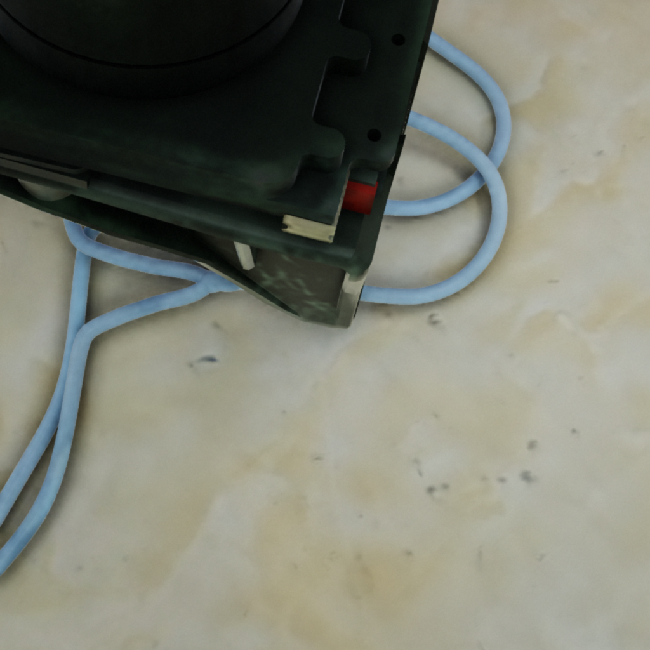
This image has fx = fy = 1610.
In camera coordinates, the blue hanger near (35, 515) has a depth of 0.348 m.
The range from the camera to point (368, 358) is 0.374 m.
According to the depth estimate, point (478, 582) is 0.350 m from the camera.
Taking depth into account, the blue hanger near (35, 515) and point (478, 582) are 0.097 m apart.
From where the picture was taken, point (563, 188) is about 0.392 m away.
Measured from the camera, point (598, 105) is 0.402 m away.
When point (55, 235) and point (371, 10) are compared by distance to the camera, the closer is point (371, 10).
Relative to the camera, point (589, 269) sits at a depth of 0.382 m.
